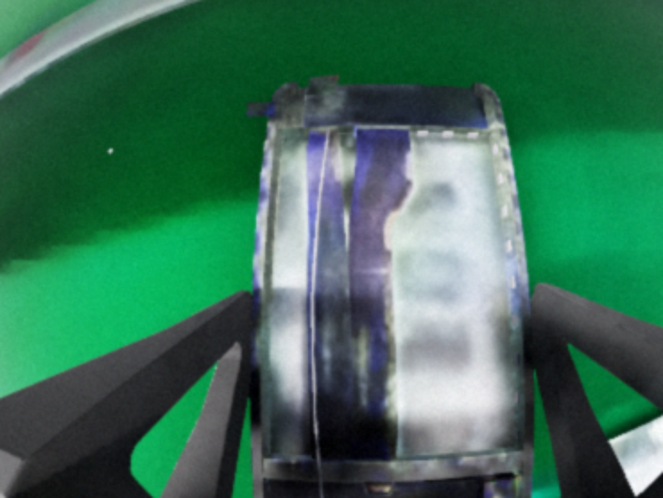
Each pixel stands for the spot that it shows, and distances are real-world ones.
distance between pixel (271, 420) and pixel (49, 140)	21.3 cm
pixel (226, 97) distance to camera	17.1 cm
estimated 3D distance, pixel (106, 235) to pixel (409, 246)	13.8 cm
